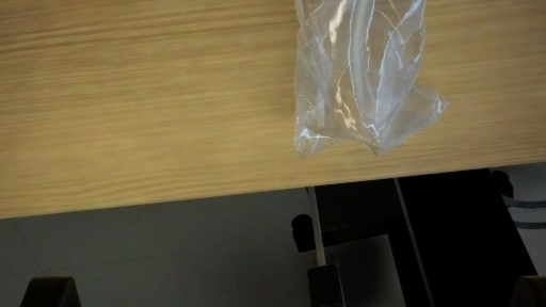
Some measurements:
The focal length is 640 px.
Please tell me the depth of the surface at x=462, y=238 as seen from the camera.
54.8 cm
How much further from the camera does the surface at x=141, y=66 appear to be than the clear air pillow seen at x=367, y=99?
8.1 cm
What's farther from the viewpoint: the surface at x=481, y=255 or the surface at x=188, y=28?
the surface at x=481, y=255
